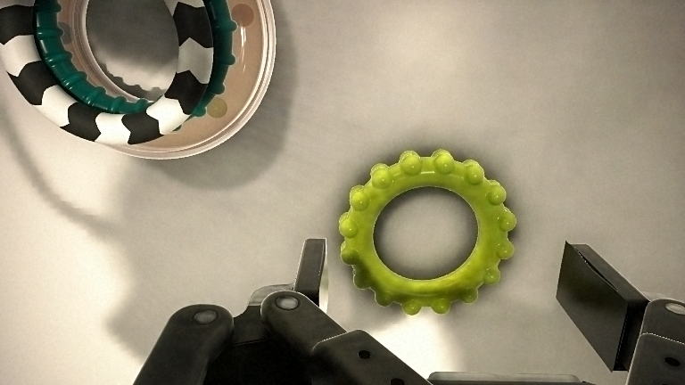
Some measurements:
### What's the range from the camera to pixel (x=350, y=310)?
20.7cm from the camera.

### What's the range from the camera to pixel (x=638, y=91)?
17.5cm from the camera.

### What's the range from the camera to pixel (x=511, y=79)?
17.4cm from the camera.

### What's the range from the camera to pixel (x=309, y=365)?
9.8cm from the camera.

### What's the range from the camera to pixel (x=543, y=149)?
18.3cm from the camera.

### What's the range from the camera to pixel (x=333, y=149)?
18.4cm from the camera.

